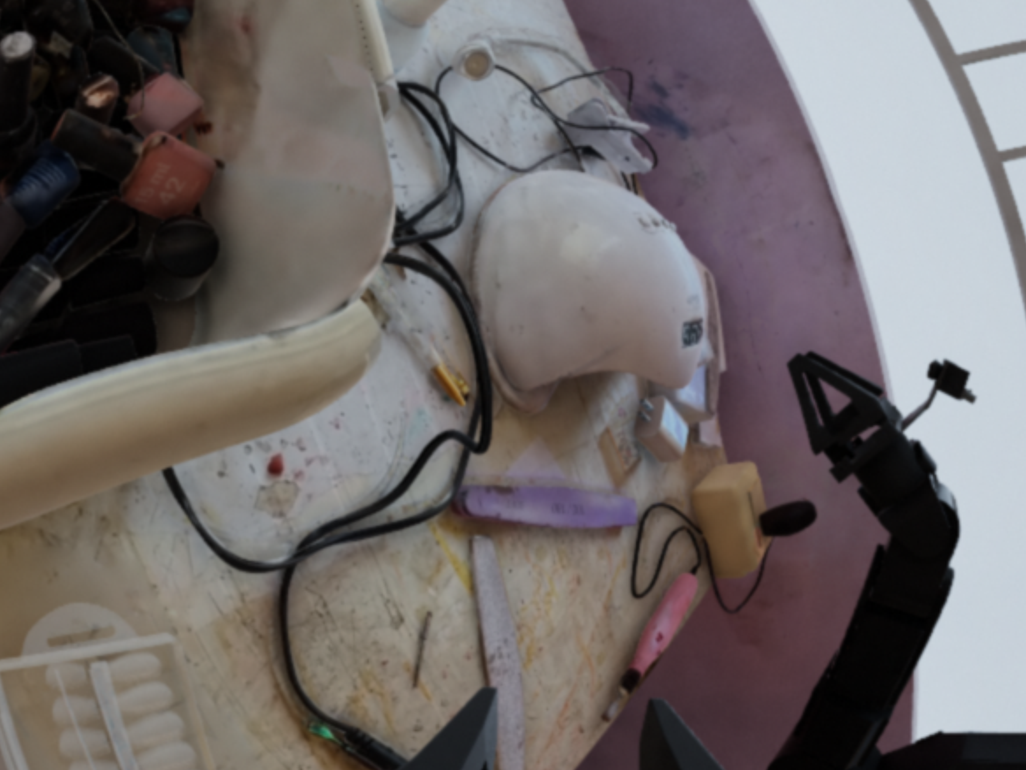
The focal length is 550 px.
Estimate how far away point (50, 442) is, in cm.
6.5
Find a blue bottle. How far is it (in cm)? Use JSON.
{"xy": [41, 187], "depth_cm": 11.5}
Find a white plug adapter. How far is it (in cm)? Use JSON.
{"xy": [652, 433], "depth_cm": 44.1}
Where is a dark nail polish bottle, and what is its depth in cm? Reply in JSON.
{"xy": [23, 139], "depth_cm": 10.5}
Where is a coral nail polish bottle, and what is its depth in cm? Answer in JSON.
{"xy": [144, 176], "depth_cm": 14.9}
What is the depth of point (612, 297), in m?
0.31
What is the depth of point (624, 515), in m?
0.41
